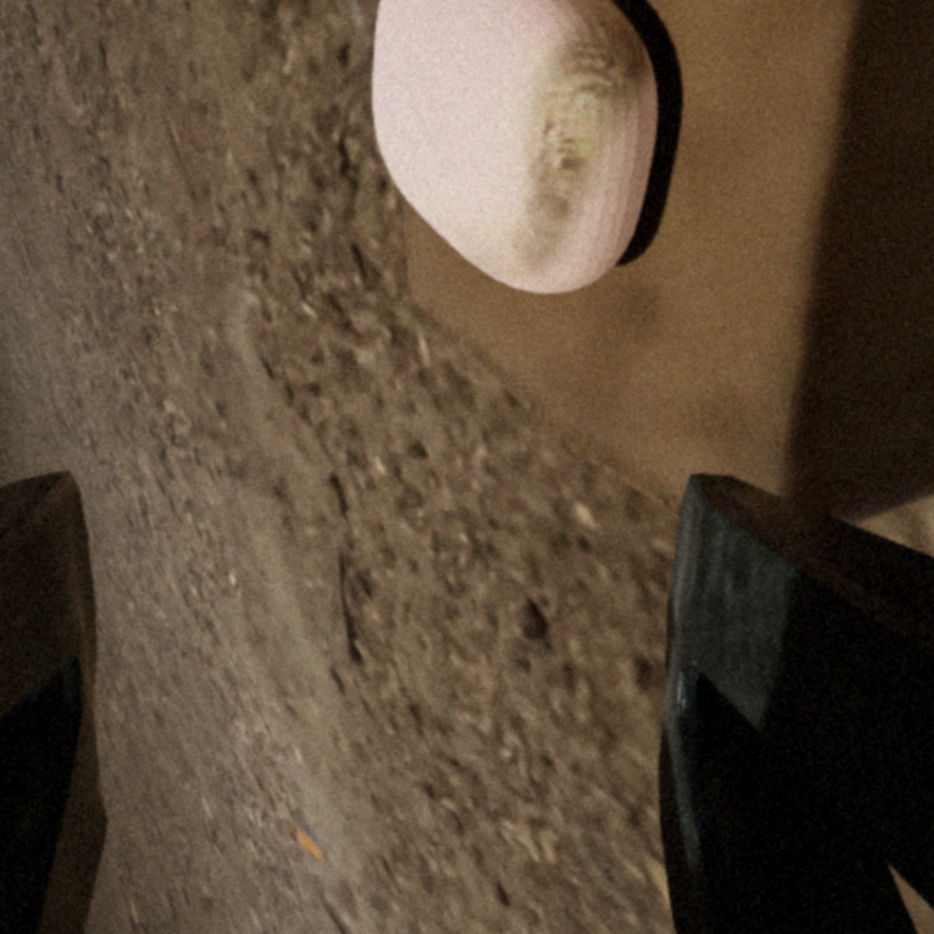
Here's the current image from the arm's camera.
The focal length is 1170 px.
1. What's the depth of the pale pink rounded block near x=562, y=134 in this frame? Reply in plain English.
Measured from the camera, the pale pink rounded block near x=562, y=134 is 160 millimetres away.
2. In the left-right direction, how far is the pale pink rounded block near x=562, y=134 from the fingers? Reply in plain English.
The off-center distance of the pale pink rounded block near x=562, y=134 from the gripper centerline is 26 millimetres to the right.
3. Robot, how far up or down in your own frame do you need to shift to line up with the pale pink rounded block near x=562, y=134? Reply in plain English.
The up/down move of the end effector in its own frame that lines it up with the pale pink rounded block near x=562, y=134 is 3 millimetres up.
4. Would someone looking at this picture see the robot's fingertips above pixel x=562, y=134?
No.
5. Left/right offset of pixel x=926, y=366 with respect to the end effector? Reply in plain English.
The left/right displacement of pixel x=926, y=366 relative to the tool tip is 82 millimetres to the right.
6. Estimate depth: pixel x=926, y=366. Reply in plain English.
The range from the camera to pixel x=926, y=366 is 174 millimetres.
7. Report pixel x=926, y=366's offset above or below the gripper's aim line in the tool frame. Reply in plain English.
For the arm to point straight at pixel x=926, y=366, its up/down shift in gripper coordinates is 31 millimetres down.
